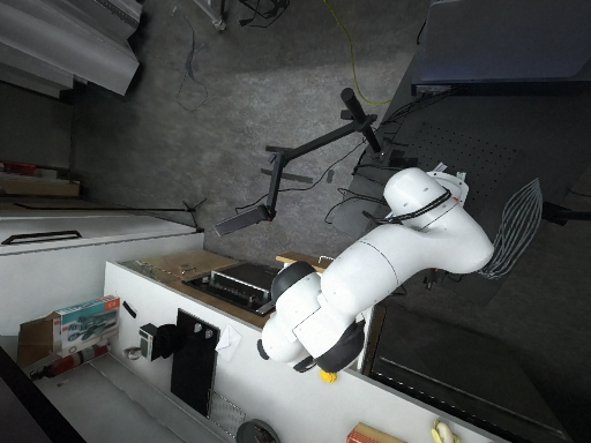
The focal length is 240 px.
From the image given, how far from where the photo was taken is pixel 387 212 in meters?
0.904

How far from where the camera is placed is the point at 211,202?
2.299m

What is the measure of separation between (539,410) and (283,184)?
69.40 inches

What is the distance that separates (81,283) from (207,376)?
3.427 ft

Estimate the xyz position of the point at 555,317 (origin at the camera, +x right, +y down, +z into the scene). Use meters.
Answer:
(1.385, 0.513, 1.255)

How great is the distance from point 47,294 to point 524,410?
229.7 cm

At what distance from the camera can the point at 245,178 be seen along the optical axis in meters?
2.115

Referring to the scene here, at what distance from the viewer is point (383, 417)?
2.689 ft

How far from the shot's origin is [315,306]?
43.1cm

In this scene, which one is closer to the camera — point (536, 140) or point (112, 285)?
point (536, 140)

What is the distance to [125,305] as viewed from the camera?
4.810ft

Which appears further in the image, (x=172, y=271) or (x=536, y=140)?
(x=172, y=271)

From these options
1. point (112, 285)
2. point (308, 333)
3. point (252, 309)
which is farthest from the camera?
point (112, 285)

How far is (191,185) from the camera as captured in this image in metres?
2.416

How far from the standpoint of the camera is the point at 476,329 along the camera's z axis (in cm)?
140.9

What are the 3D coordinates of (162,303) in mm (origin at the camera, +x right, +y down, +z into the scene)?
(-748, 463, 1324)

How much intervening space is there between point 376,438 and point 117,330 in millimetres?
1585

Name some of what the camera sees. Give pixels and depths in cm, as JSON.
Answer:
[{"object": "cookware box", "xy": [73, 321], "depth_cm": 130.1}, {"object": "dark grey round pan", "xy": [247, 436], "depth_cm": 108.2}]
